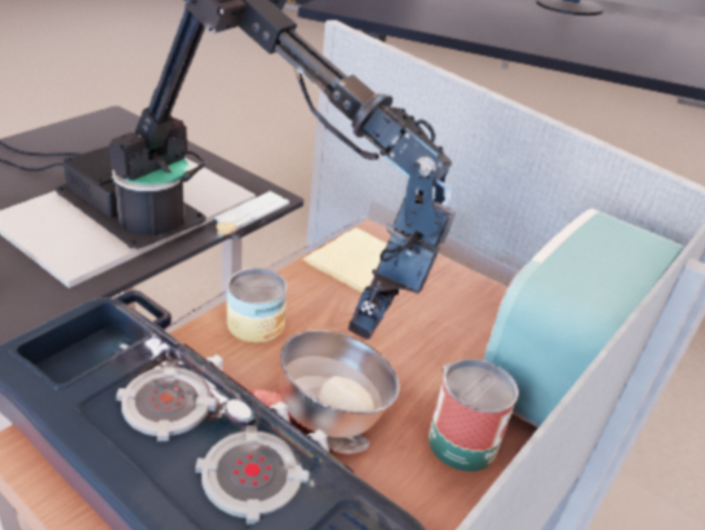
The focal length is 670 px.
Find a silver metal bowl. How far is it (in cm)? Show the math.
Location: (364, 367)
Endpoints: (280, 383), (398, 383)
Apparent span = 398 - 280 = 118 px
Physical span ≈ 11.7 cm
Distance = focal length × physical span / apparent span = 670 × 11.7 / 118 = 66.4 cm
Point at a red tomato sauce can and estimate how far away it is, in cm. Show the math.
Location: (464, 452)
Endpoints: (432, 420), (500, 442)
Apparent span = √((500 - 432)² + (442 - 420)²) = 71 px
Physical span ≈ 6.2 cm
Distance = focal length × physical span / apparent span = 670 × 6.2 / 71 = 58.5 cm
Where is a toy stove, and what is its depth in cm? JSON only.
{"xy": [180, 490], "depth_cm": 53.6}
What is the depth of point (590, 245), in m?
0.667
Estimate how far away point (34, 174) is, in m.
1.032
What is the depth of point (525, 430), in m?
0.666
